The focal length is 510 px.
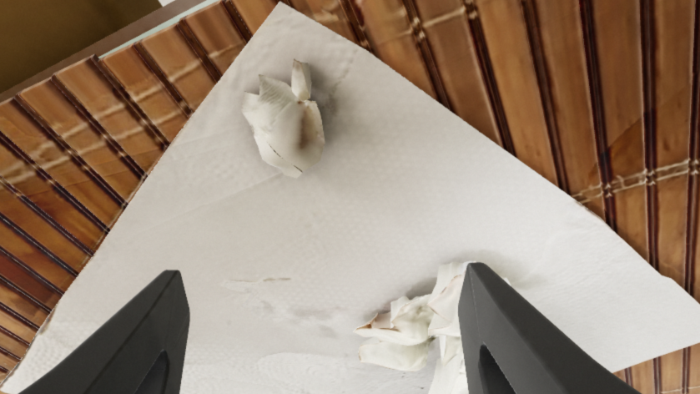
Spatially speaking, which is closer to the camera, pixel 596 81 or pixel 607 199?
pixel 596 81

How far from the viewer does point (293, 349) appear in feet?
0.671

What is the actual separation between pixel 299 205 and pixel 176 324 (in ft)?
0.210

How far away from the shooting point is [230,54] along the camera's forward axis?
0.121 m

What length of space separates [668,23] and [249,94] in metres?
0.100

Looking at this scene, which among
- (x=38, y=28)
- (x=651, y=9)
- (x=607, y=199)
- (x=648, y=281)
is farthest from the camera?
(x=38, y=28)

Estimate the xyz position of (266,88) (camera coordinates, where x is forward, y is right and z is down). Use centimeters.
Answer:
(12.4, -2.0, -2.6)

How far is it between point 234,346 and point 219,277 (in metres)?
0.041

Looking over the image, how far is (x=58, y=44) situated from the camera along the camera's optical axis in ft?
1.421

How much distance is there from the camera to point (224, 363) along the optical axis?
207mm

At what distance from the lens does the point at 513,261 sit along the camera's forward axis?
177 millimetres

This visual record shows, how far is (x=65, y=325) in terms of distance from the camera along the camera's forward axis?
0.600ft

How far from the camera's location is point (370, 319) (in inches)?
7.61

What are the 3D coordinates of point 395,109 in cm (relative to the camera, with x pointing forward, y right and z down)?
(13.2, 1.2, -2.2)

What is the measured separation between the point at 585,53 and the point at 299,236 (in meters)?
0.095

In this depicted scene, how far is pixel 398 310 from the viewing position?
0.175 m

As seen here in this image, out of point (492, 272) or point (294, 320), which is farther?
point (294, 320)
